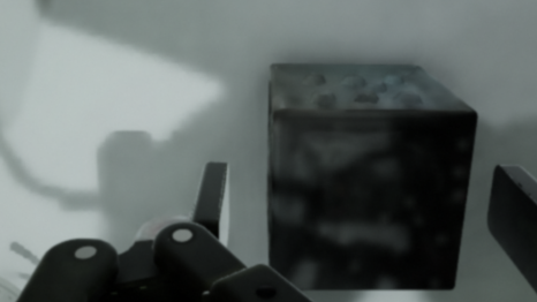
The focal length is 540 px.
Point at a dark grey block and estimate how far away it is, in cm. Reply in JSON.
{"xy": [385, 182], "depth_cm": 14.7}
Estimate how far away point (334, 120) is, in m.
0.142
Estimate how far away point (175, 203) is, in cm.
20.7
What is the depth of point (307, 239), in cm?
15.4
